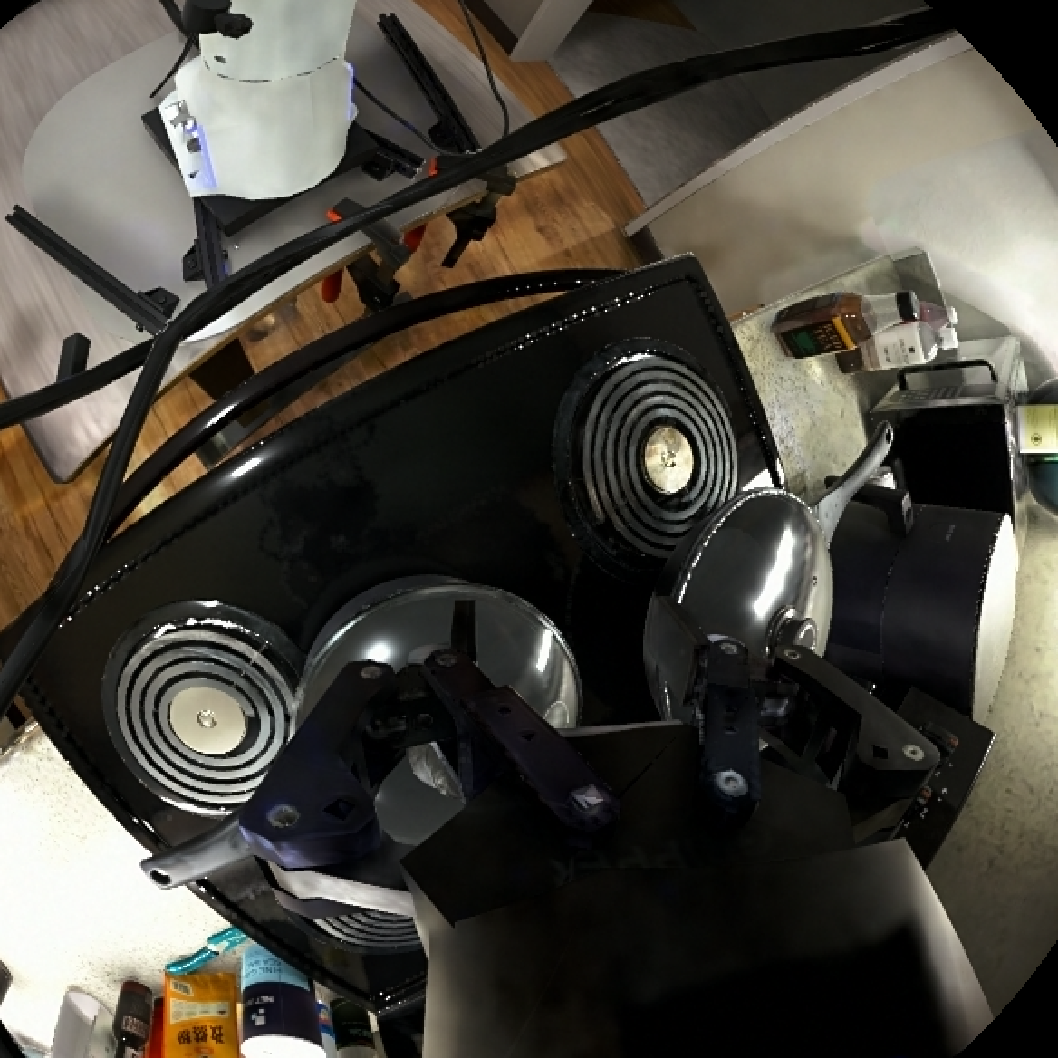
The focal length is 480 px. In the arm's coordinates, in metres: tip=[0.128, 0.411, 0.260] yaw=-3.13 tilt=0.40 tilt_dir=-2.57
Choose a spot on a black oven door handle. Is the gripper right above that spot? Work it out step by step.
Black oven door handle: at (220, 421)
Spot straight below the gripper: (429, 552)
Error right in the picture: about -0.166 m
Error up in the picture: about 0.110 m
Picture right, in the arm's axes = (cos(yaw), sin(yaw)) = (cos(-3.13), sin(-3.13)) = (-1.000, -0.012)
Picture up, in the arm's axes = (-sin(yaw), cos(yaw)) = (0.012, -1.000)
Move = error right * picture right + error up * picture up = -0.166 * (-1.000, -0.012) + 0.110 * (0.012, -1.000) = (0.167, -0.108) m
New position = tip + move = (0.128, 0.411) + (0.167, -0.108) = (0.295, 0.303) m
Distance to move = sqrt(0.167^2 + (-0.108)^2) = 0.199 m
Lined up (within 0.02 m)? 0.199 >= 0.02, so no
